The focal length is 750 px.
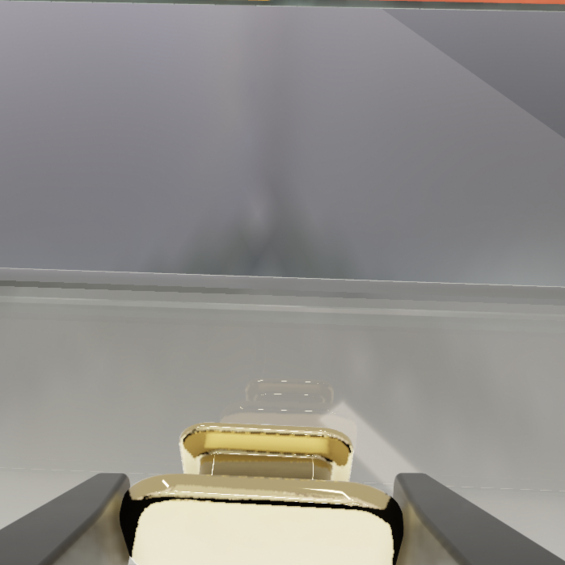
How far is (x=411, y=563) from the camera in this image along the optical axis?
86 millimetres

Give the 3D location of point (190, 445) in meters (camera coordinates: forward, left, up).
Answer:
(0.098, 0.012, -0.021)

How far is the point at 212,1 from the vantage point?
12.4 centimetres

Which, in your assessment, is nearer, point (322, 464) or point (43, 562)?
point (43, 562)

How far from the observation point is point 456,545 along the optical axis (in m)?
0.074

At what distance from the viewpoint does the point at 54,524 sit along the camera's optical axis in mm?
79

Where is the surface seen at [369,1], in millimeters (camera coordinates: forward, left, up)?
(123, -14, 46)

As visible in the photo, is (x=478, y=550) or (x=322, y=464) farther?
(x=322, y=464)

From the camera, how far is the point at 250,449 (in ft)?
0.322

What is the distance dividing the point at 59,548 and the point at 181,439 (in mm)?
27

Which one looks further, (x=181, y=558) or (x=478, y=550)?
(x=181, y=558)

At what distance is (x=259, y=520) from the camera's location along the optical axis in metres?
0.089

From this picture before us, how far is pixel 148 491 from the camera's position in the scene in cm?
8.8

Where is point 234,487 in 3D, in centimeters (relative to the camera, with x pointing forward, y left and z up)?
(8.7, 0.6, -2.4)

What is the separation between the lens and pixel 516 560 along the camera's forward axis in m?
0.070

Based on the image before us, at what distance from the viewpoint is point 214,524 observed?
90 millimetres

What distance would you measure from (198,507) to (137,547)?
14 millimetres

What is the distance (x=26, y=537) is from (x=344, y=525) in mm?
36

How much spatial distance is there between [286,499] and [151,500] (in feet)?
0.052
